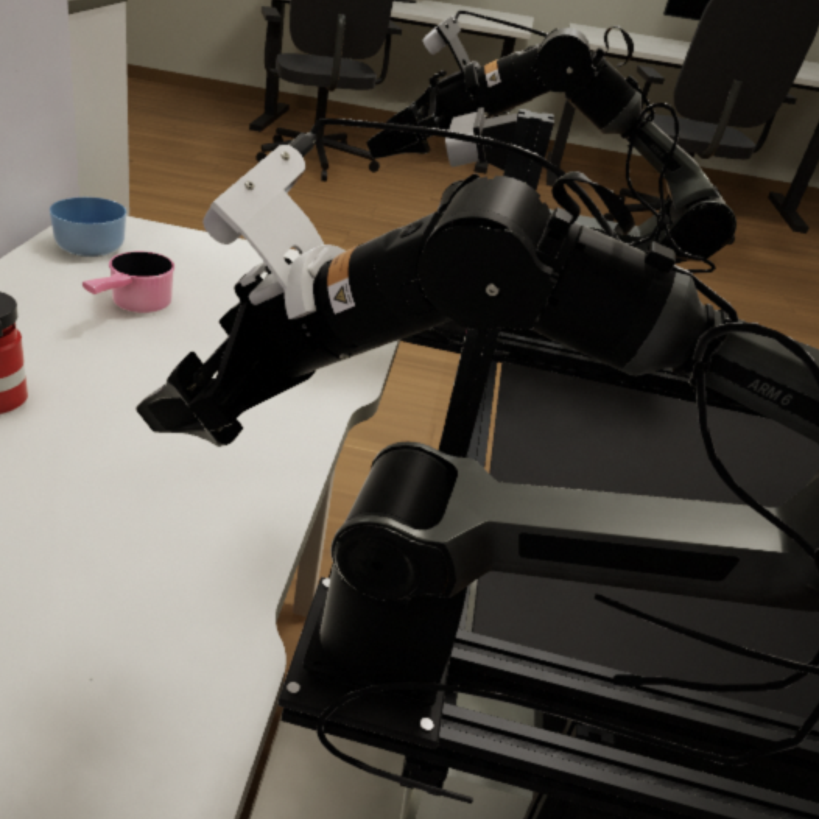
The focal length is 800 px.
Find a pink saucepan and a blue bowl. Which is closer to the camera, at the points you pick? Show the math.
Pink saucepan: pixel (153, 291), depth ≈ 107.0 cm
Blue bowl: pixel (81, 217), depth ≈ 126.6 cm
Depths: 107.0 < 126.6
Closer: pink saucepan
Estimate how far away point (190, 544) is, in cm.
73.5
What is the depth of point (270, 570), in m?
0.720
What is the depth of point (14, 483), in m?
0.775
